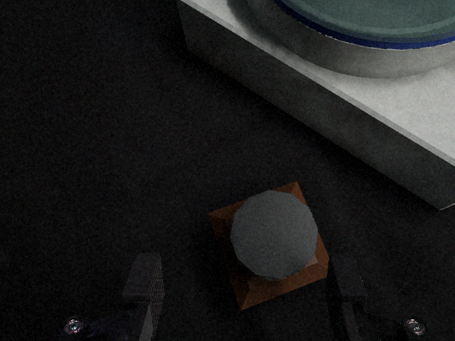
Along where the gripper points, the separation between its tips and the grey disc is 28 millimetres.
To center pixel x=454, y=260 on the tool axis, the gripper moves 114 millimetres right and 54 millimetres down.
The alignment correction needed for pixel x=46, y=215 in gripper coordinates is 112 millimetres left and 38 millimetres down.
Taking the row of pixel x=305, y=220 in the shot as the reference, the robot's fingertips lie below it.
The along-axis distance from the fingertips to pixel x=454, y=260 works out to 71 millimetres.
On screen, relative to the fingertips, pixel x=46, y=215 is higher.
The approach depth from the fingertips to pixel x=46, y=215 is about 91 millimetres.
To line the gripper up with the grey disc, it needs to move 13 millimetres right.
